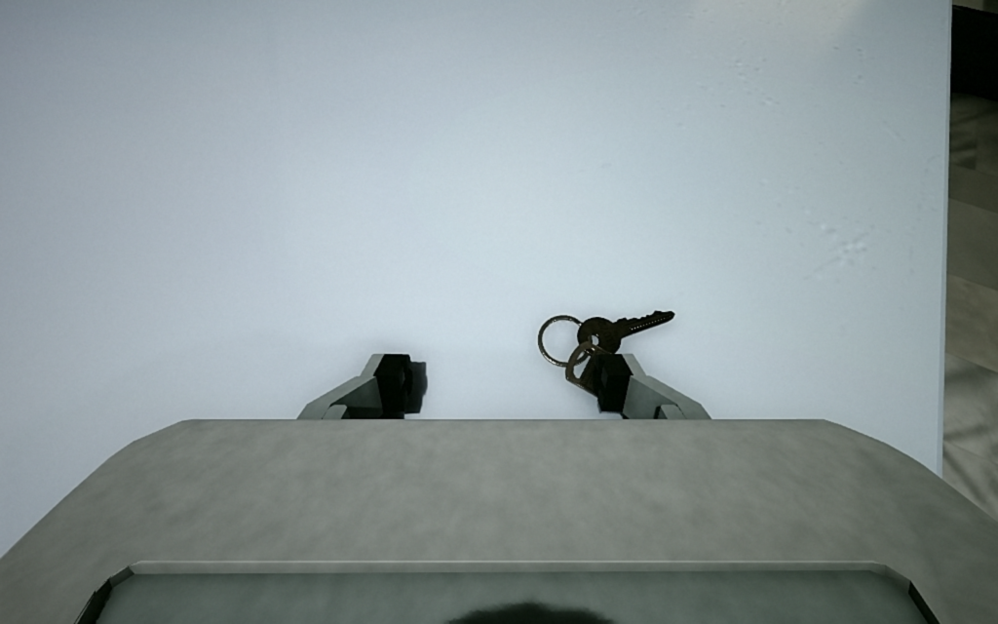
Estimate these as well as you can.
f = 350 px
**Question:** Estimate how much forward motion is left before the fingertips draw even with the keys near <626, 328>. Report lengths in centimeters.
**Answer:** 1.7 centimeters

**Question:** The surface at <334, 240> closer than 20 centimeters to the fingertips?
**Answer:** Yes

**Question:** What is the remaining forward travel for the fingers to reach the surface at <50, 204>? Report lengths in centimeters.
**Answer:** 8.6 centimeters

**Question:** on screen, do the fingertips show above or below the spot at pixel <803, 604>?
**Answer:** Above

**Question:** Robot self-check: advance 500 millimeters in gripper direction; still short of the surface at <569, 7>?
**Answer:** No

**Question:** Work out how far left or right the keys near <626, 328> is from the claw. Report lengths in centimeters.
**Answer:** Right: 5.7 centimeters

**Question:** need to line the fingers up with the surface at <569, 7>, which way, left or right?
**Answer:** Right

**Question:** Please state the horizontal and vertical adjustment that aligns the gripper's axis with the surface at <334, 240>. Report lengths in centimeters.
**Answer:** Left: 9.1 centimeters; up: 3.7 centimeters

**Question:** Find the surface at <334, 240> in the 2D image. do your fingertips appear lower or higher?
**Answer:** Lower

